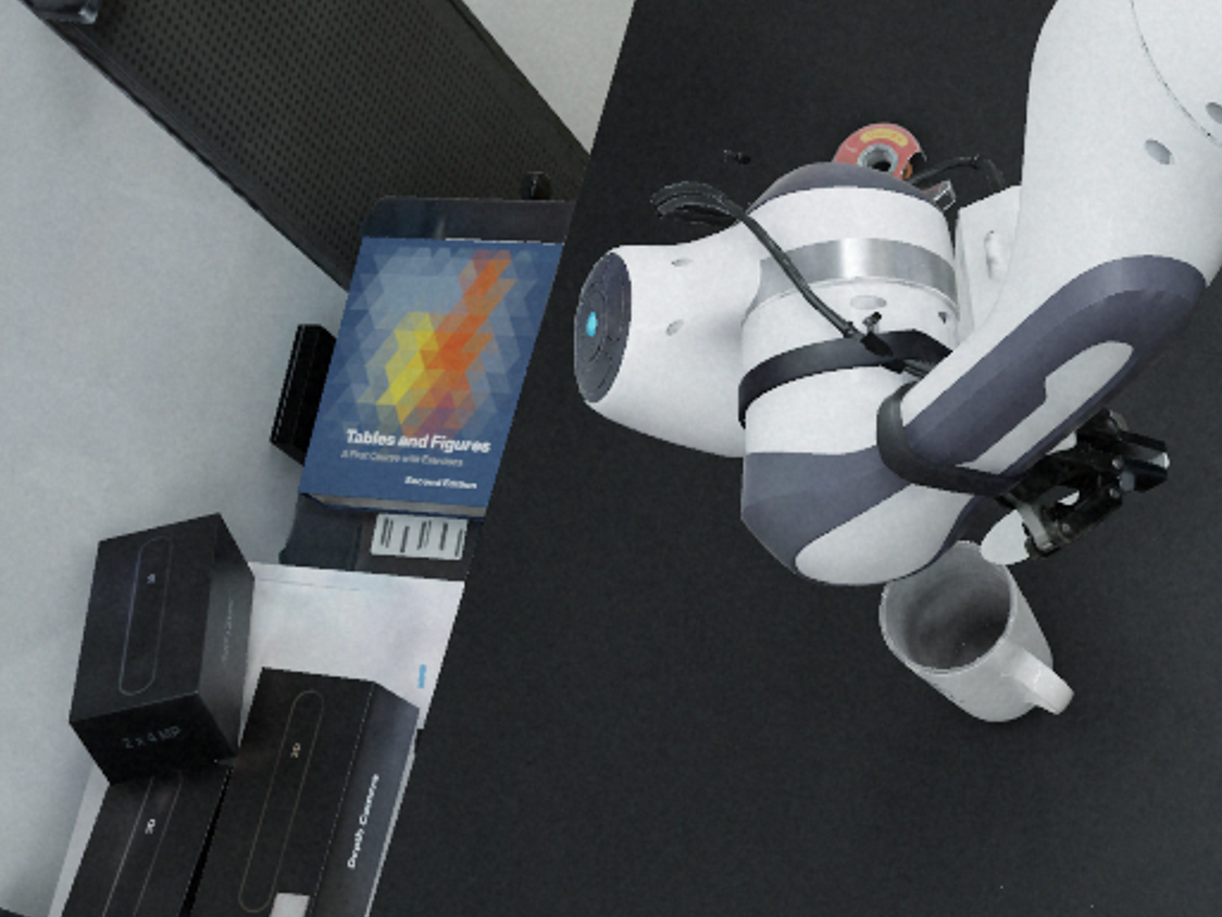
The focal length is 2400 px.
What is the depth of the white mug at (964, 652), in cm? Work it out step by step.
Physical size ≈ 7.9 cm
Edge pixels: (922, 677), (1031, 614)
Size in pixels = √((1031 − 922)² + (677 − 614)²) = 126 px
Distance = focal length × physical size ÷ size in pixels = 2400 × 7.9 ÷ 126 = 150.5 cm
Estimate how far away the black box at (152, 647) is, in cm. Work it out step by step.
Physical size ≈ 12.5 cm
Edge pixels: (81, 640), (247, 657)
Size in pixels = √((247 − 81)² + (657 − 640)²) = 167 px
Distance = focal length × physical size ÷ size in pixels = 2400 × 12.5 ÷ 167 = 179.6 cm
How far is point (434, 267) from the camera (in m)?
2.06
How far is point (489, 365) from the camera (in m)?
2.01
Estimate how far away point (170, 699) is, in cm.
177.9
